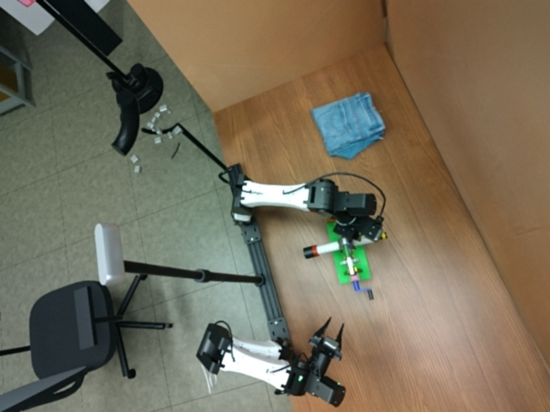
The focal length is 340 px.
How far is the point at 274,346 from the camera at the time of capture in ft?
3.503

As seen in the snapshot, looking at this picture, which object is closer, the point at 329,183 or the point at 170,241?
the point at 329,183

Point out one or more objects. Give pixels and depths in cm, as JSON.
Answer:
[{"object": "folded blue jeans", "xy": [351, 114], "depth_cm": 134.6}]

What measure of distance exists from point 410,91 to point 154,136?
1835 millimetres

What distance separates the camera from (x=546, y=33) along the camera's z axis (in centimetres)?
58.6

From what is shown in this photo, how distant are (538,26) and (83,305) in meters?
1.791

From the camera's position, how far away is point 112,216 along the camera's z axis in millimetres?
2447

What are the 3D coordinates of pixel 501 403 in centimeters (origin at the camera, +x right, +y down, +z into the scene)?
(70.4, 61.3, 107.0)

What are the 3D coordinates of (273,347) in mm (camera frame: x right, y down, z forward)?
(-6, 438, 1061)

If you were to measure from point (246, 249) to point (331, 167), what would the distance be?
0.973 m

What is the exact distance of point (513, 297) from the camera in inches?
43.93

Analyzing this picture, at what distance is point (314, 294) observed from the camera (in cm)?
127.9

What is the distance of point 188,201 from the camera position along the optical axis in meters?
2.330

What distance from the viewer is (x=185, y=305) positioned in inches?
85.19

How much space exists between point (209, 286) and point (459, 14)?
1.850m

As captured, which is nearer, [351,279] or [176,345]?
[351,279]

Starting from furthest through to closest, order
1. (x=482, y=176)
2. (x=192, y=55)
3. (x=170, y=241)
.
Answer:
(x=170, y=241), (x=192, y=55), (x=482, y=176)

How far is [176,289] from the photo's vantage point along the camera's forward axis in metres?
2.203
